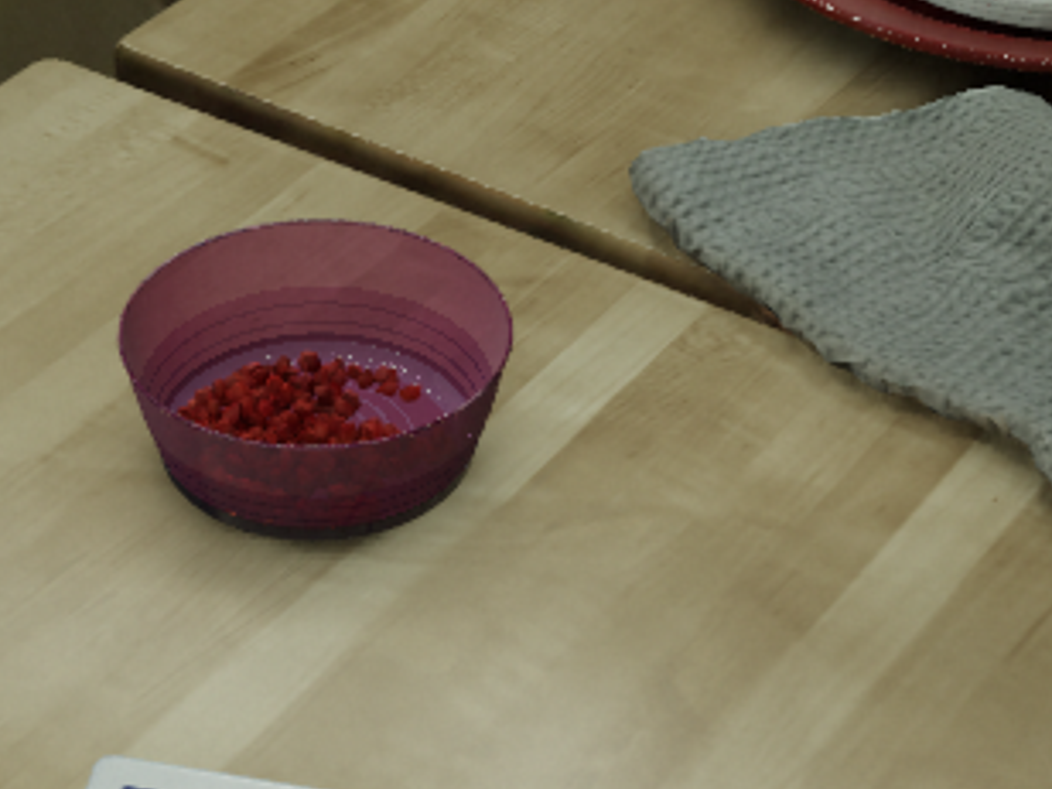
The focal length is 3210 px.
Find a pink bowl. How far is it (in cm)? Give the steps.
Position in the image: (442, 326)
Edge pixels: (130, 380), (498, 380)
Apparent span = 498 - 130 = 368 px
True span ~ 11.3 cm
Distance = focal length * true span / apparent span = 3210 * 11.3 / 368 = 98.6 cm
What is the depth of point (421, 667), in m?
0.912
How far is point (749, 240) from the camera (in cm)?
106.3
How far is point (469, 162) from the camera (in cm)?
112.5
